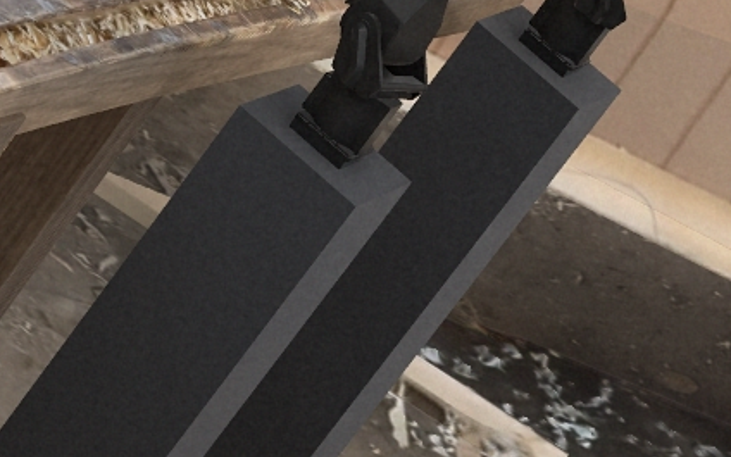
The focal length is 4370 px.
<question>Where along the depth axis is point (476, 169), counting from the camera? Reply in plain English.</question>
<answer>Its depth is about 4.5 m.</answer>
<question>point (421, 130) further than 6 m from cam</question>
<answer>no</answer>
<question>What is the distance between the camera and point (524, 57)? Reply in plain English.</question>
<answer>The camera is 4.5 m from point (524, 57).</answer>
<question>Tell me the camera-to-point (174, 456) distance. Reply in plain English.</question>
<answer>The depth is 4.0 m.</answer>
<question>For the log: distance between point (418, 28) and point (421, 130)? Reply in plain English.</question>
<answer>About 0.6 m, straight-line.</answer>
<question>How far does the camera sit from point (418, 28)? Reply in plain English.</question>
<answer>It's about 3.9 m away.</answer>
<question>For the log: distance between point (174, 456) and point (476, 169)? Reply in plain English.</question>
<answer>Straight line: 0.6 m.</answer>
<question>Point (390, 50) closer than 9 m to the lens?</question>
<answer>yes</answer>
